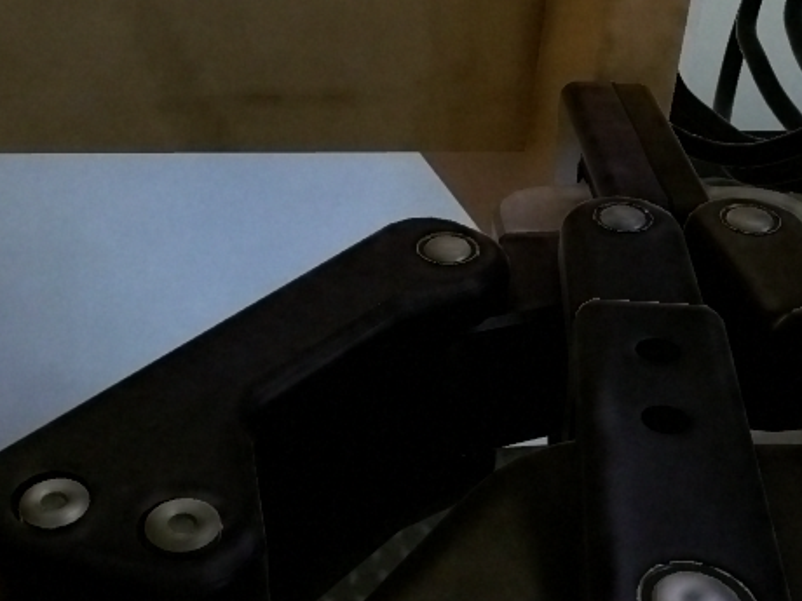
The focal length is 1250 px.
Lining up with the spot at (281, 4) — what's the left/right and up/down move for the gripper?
Left by 1.8 inches, then up by 0.5 inches.

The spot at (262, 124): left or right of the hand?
Left.

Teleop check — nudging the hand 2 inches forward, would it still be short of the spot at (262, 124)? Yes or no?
No.

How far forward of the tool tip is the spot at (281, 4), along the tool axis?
1.0 inches.

